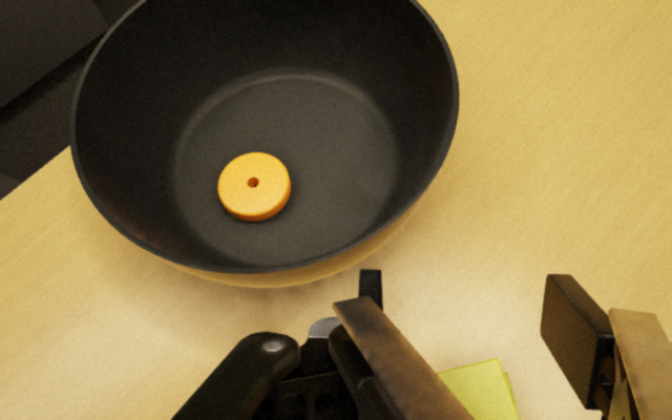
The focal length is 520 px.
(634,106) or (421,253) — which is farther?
(634,106)

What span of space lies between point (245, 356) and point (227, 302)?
0.504 ft

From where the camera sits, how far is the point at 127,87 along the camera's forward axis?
0.27 metres

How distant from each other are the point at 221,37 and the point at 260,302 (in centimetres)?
15.0

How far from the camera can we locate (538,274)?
0.845ft

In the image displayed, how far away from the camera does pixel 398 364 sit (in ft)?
0.31

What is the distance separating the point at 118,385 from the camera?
246 millimetres

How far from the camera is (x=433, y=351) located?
0.803 ft

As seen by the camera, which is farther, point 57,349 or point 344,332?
point 57,349

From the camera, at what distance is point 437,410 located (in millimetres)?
83

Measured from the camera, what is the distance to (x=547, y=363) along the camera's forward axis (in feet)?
0.79

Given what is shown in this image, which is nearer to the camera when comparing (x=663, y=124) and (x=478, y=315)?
(x=478, y=315)

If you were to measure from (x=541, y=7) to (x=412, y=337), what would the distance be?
0.23 m

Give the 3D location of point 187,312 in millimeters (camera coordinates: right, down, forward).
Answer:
(-74, 51, 259)

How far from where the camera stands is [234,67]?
0.31m

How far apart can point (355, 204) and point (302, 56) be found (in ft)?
0.32

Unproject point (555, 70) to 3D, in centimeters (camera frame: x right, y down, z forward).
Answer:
(13.1, -8.3, 31.0)
